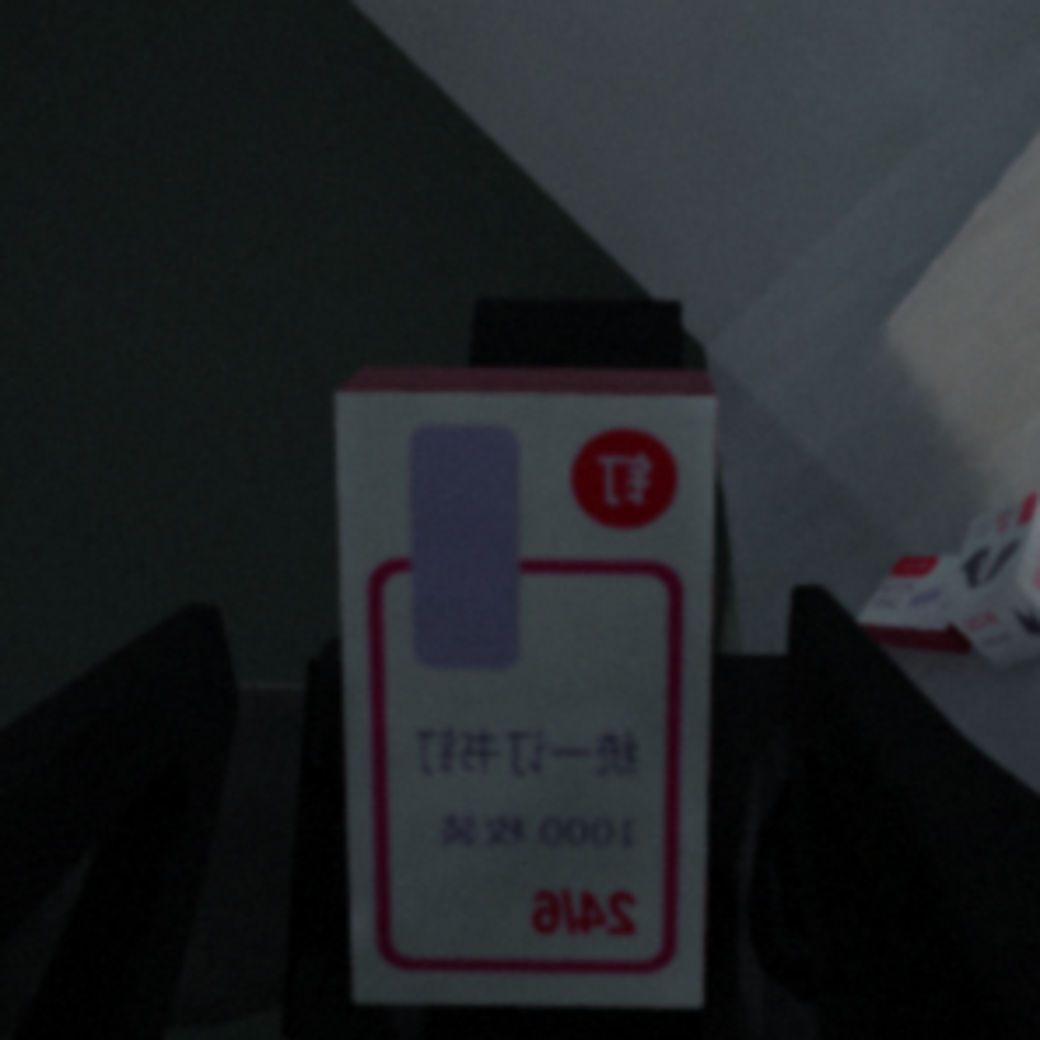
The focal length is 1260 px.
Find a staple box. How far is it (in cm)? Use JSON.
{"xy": [583, 744], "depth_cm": 13.1}
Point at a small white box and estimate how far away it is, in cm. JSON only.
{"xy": [992, 597], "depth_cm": 44.3}
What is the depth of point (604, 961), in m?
0.135
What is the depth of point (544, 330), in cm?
25.2
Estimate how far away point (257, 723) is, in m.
0.349
